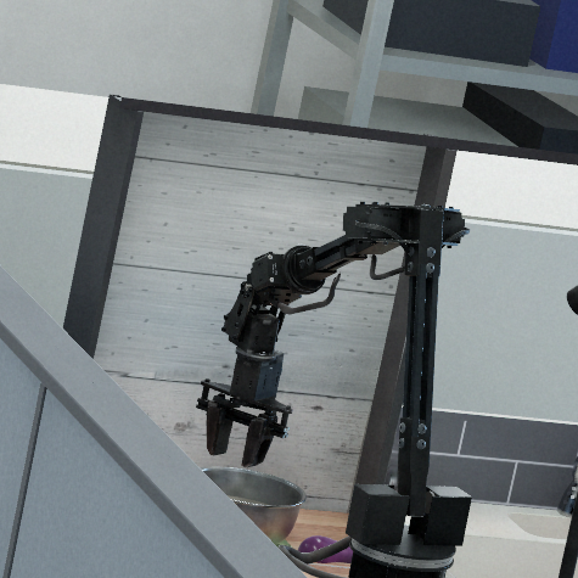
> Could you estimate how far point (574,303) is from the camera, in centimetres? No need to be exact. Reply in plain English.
That's 418cm.
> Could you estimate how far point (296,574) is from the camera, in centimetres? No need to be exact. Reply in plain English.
That's 366cm.
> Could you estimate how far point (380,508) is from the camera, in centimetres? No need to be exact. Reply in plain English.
That's 417cm.
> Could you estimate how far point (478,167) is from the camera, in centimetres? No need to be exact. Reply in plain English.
That's 556cm.
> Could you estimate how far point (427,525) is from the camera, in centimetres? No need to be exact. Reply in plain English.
That's 419cm.
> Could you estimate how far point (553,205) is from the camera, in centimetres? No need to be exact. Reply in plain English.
That's 543cm.
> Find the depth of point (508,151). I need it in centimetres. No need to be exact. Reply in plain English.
458cm or so.
